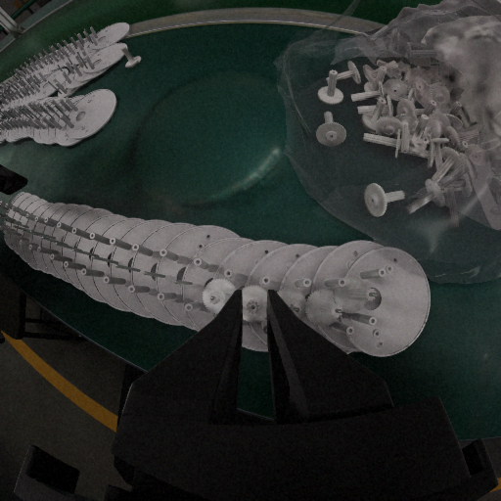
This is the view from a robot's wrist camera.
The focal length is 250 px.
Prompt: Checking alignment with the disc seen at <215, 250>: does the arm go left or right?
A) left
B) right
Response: A

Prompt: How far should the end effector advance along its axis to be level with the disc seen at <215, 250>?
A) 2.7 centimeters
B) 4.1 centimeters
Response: B

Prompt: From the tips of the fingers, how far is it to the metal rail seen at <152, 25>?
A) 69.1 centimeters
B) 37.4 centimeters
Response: B

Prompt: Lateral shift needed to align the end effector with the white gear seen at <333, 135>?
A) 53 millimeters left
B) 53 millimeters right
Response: B

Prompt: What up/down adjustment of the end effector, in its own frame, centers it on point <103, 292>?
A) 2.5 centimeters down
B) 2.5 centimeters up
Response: A

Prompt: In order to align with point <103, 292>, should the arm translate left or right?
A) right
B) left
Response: B

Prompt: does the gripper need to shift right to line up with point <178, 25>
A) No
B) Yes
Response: A

